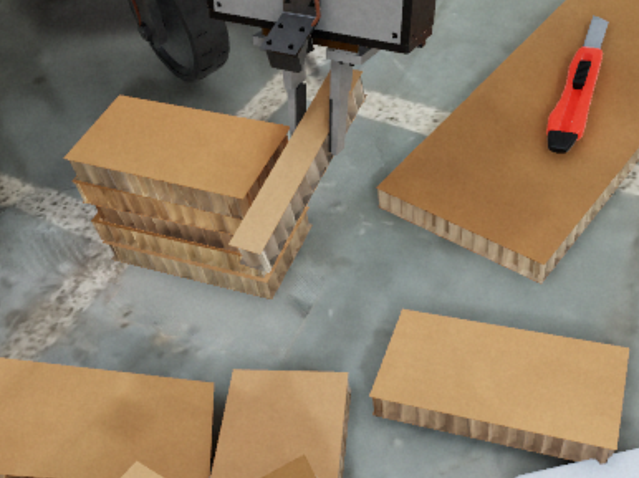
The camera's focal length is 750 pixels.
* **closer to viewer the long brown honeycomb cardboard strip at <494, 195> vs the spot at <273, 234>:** The spot at <273, 234>
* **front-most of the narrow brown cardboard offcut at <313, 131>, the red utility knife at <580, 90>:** The narrow brown cardboard offcut
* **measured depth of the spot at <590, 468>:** 0.528m
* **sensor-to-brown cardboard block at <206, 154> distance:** 0.639m
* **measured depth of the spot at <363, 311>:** 0.669m
